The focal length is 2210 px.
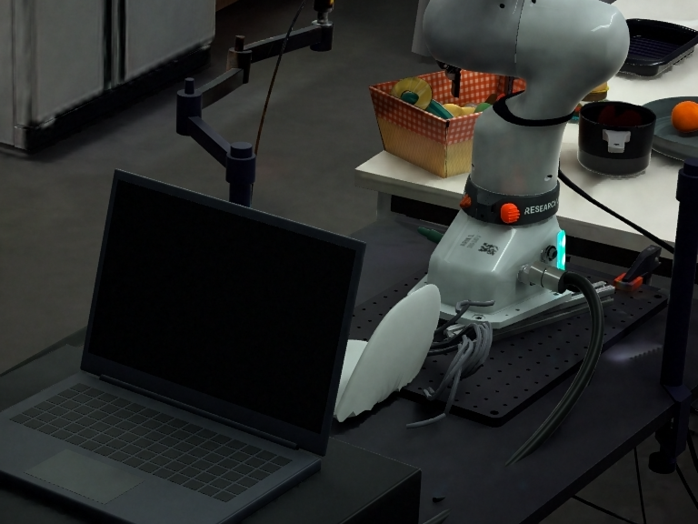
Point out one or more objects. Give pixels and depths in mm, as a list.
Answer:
- open laptop computer [215, 403]: 2314 mm
- small black pot [617, 151]: 3121 mm

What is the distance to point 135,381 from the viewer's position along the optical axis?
2369 millimetres

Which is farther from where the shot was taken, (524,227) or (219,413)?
(524,227)

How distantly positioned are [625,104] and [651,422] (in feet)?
2.66

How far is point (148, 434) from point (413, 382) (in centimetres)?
45.4

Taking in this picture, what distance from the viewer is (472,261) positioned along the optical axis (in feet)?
8.98

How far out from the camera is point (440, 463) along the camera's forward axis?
2471mm

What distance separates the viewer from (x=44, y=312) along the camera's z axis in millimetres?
4496

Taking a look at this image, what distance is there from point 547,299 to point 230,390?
0.62 metres

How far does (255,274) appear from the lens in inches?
89.73

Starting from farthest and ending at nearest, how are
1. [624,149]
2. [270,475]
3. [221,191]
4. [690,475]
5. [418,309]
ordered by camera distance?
[221,191], [690,475], [624,149], [418,309], [270,475]

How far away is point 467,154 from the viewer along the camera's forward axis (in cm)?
318.5

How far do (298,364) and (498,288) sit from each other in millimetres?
536

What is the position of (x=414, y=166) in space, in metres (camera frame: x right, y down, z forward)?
(0.096, -0.140, 3.225)

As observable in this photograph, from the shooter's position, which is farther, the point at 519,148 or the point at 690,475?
the point at 690,475

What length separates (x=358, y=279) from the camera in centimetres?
221.6

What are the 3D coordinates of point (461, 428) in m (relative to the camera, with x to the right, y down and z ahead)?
(0.130, 0.193, 2.552)

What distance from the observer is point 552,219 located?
109.99 inches
